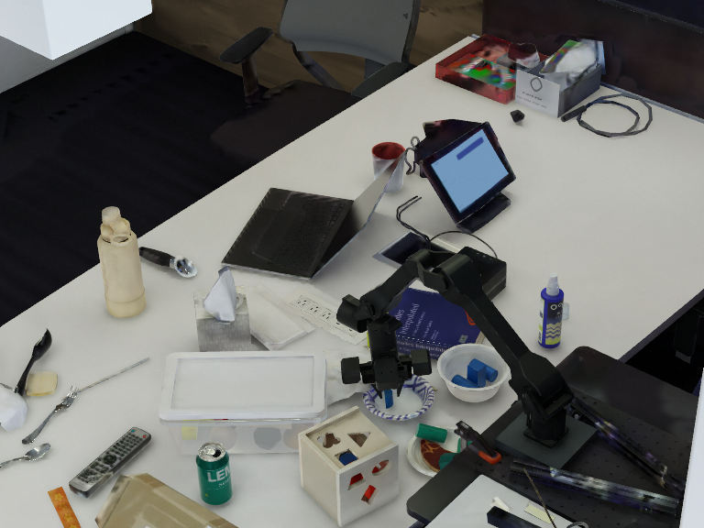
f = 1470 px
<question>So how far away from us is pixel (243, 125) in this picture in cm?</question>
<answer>461</answer>
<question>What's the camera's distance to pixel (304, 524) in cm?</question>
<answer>285</answer>
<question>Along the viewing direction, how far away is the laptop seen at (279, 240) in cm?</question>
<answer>360</answer>
